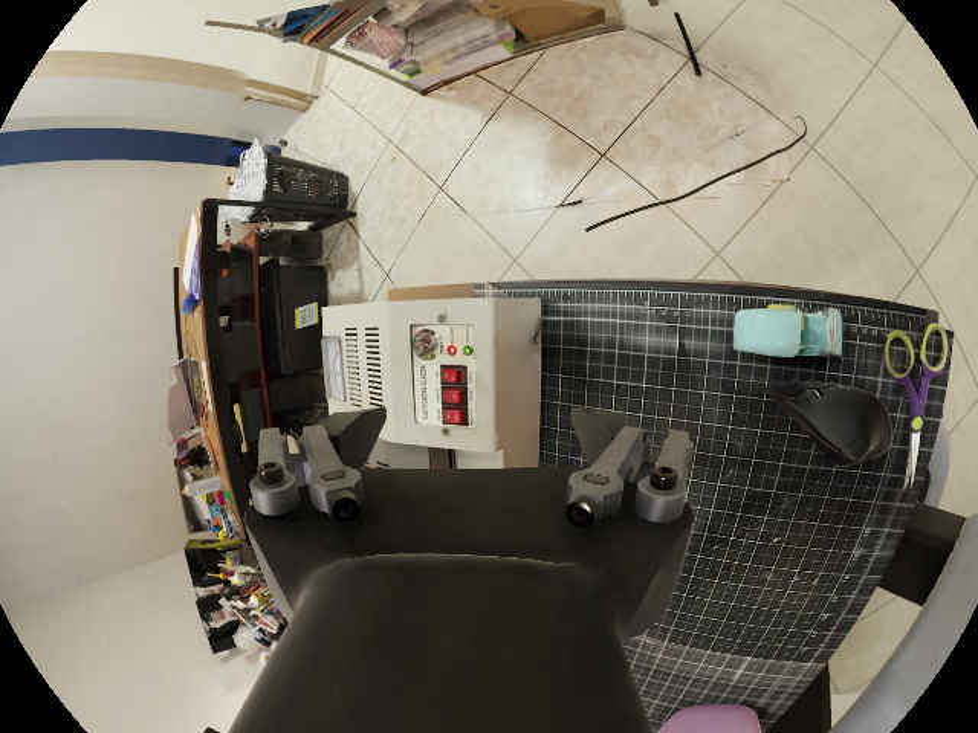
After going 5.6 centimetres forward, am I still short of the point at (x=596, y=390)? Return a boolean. True
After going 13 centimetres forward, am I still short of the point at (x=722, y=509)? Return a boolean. False
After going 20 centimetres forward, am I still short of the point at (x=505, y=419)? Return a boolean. False
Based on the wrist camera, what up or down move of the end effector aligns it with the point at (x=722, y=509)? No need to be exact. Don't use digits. Eleven centimetres down.
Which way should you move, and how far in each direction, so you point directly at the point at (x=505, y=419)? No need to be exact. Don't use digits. Two centimetres right, then four centimetres down.
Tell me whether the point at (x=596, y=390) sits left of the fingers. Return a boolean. False
